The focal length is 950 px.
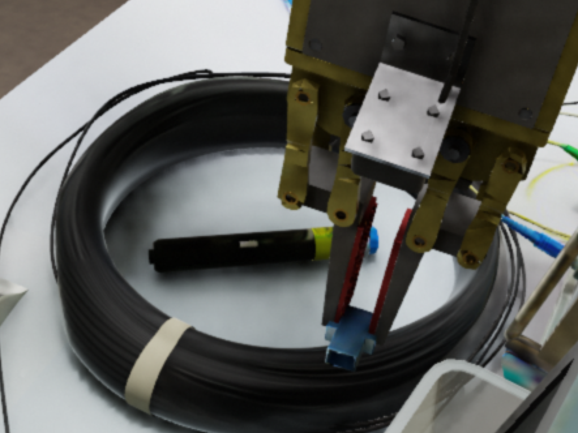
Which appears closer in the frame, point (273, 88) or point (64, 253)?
point (64, 253)

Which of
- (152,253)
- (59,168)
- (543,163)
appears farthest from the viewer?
(543,163)

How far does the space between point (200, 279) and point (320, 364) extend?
5.43 inches

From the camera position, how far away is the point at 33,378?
1.873 ft

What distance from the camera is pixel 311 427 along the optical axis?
0.542m

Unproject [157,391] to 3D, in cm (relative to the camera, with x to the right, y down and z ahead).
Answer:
(-7.1, 9.6, 53.6)

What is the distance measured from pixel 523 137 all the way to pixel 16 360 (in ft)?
1.249

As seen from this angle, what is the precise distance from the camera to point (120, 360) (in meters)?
0.545

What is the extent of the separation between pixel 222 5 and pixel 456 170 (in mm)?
650

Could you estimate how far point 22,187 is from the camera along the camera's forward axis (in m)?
0.677

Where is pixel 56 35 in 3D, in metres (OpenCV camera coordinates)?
(-0.520, -0.410, 2.224)

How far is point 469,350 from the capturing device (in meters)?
0.593

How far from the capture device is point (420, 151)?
0.923 ft

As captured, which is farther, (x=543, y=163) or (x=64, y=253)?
(x=543, y=163)

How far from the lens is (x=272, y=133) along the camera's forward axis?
74.6 centimetres

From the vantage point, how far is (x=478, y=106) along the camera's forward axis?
0.299 meters

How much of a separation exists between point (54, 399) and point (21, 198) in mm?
181
